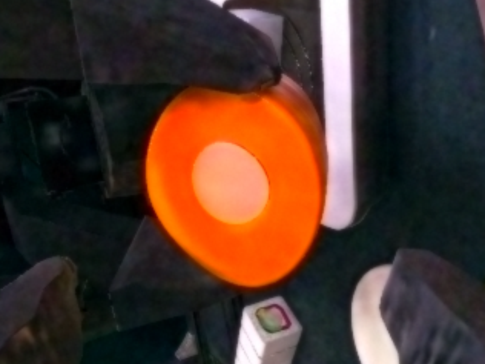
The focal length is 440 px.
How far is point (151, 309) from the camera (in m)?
0.09
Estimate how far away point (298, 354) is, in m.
0.38
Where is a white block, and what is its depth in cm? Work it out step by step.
Pixel: (270, 327)
Edge pixels: (260, 302), (284, 350)
Size in the image = √((284 − 260)² + (350 − 302)²) = 54 px
Physical size ≈ 4.2 cm
Depth = focal length × physical size / size in the image = 440 × 4.2 / 54 = 34.2 cm
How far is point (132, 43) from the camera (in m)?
0.06
